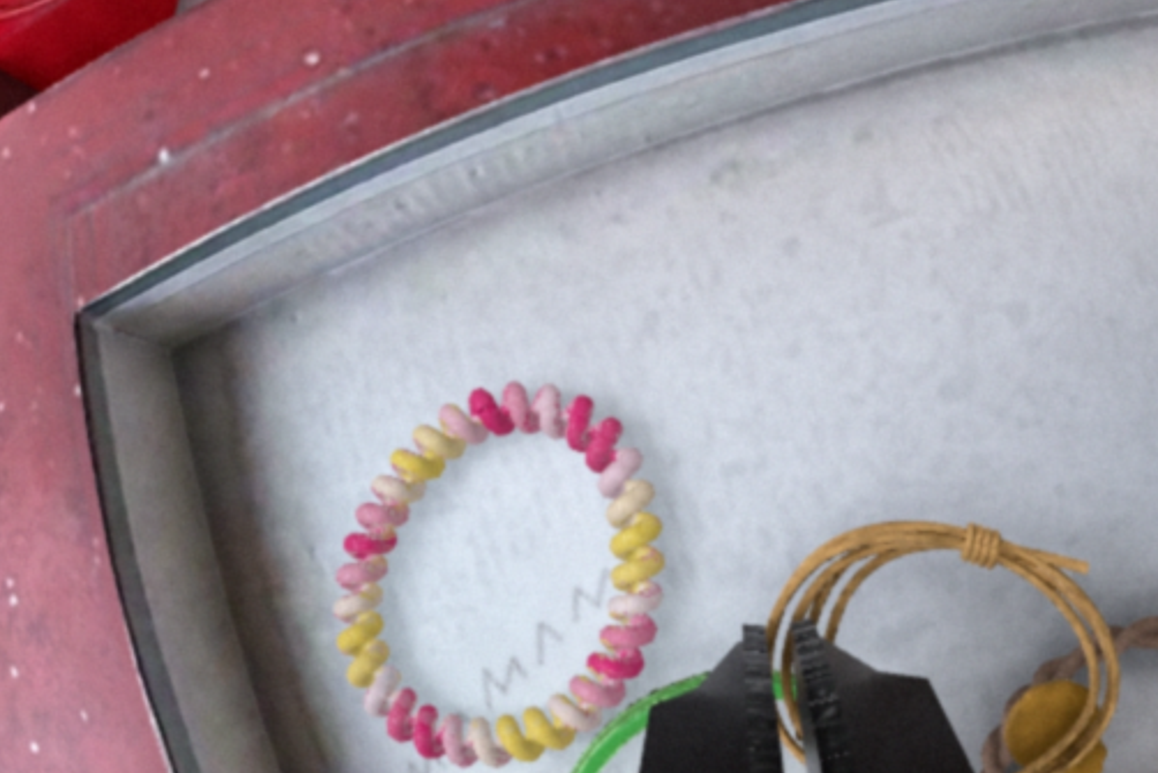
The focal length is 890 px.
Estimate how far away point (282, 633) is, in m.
0.177
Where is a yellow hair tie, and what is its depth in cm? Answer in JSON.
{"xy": [1069, 730], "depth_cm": 13.1}
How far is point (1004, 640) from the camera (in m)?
0.171
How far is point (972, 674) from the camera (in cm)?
17.1
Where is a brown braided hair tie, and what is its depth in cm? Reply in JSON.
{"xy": [1152, 628], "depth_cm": 16.3}
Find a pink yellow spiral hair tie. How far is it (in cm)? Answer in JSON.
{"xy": [365, 575], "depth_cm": 16.7}
